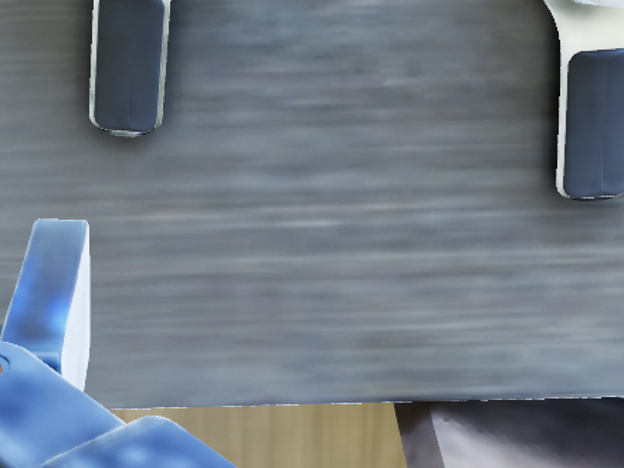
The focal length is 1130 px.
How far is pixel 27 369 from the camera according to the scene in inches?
4.40

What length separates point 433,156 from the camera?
413mm

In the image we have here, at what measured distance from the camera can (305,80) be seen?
39.8 cm

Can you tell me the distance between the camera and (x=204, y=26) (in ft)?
1.27

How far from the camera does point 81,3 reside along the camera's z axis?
38.0 cm

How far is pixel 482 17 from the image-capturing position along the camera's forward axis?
1.300 feet

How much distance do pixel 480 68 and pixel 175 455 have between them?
12.83 inches

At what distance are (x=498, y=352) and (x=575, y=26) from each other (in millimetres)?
130

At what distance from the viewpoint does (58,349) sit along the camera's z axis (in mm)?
121

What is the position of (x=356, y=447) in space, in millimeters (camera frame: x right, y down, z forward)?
(53, 255, 1349)

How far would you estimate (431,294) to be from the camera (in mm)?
434

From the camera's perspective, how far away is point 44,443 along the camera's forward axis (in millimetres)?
101

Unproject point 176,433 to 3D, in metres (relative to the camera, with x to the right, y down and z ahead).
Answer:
(-0.012, 0.017, 0.097)

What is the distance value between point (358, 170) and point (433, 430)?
0.11 metres

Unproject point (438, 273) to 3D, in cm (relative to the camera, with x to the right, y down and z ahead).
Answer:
(4.8, 1.5, 43.1)

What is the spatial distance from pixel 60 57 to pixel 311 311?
0.436 ft
